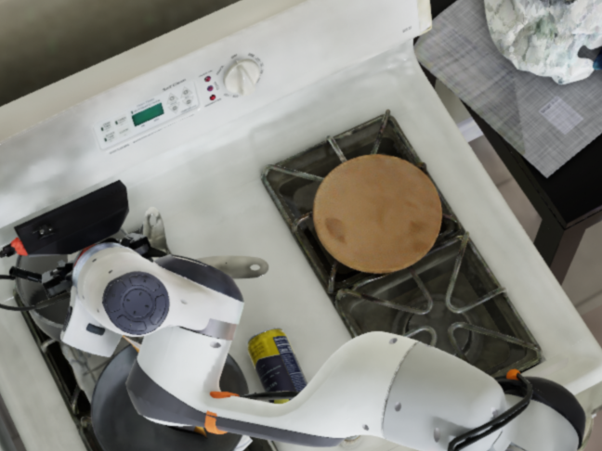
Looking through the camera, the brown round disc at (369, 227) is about 2.20m away.
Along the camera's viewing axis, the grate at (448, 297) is 2.16m out.
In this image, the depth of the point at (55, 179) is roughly 2.08m.
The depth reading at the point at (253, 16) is 2.08m.
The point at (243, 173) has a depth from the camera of 2.28m.
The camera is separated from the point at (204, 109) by 2.12m.
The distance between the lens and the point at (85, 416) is 2.13m.
